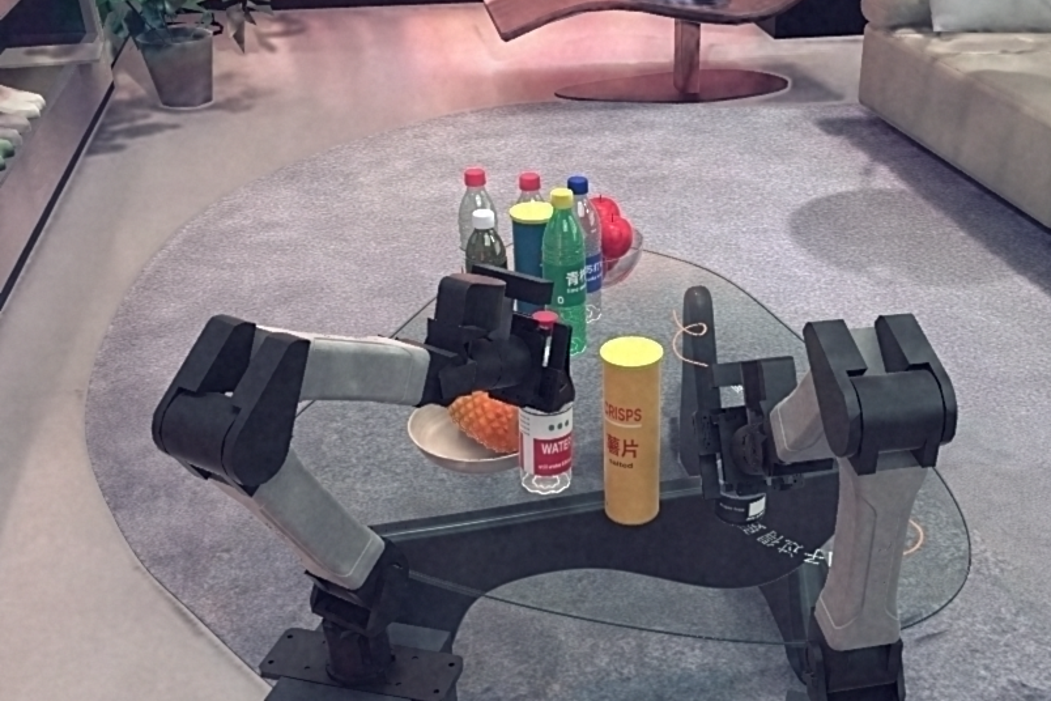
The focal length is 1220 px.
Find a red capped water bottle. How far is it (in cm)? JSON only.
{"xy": [553, 471], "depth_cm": 144.0}
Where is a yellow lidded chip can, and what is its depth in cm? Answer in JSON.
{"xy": [626, 462], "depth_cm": 141.1}
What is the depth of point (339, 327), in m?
2.726
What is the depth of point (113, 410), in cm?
240.4
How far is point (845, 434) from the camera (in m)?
0.939
